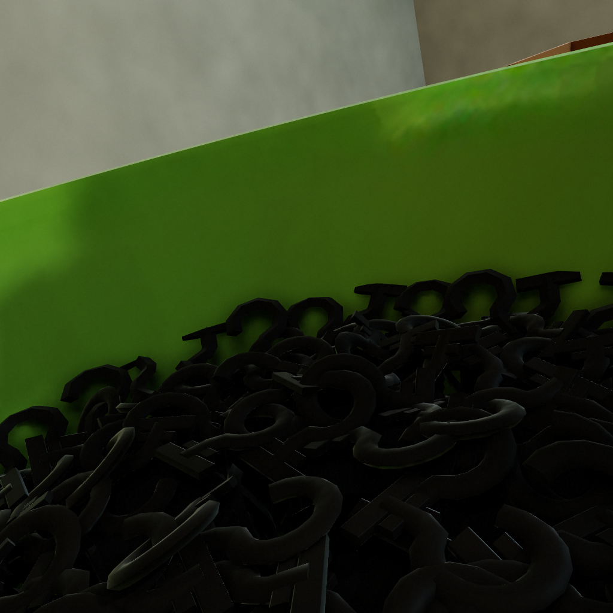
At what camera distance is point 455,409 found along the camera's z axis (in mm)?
105

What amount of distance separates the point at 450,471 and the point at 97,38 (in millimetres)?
1638

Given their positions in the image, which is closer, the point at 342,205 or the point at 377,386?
the point at 377,386

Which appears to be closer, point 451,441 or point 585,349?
point 451,441

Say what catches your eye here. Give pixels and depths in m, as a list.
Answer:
- black hooks [330,583]: 0.080 m

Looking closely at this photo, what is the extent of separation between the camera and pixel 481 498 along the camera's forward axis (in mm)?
95

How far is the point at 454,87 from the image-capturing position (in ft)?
0.574

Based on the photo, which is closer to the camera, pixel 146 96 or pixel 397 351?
pixel 397 351

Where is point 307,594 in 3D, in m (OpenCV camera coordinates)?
(0.000, 0.039, 0.073)

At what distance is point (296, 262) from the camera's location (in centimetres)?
19.2

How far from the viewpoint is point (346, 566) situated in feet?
0.292

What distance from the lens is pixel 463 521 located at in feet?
0.310

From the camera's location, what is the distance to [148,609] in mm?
82

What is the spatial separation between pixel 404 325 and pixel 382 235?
4.2cm

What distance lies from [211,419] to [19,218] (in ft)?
0.327

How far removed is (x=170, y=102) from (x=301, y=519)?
169.2 cm

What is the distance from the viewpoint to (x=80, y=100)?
1.411 m

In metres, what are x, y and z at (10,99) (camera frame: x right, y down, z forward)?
(-0.712, -0.497, 1.287)
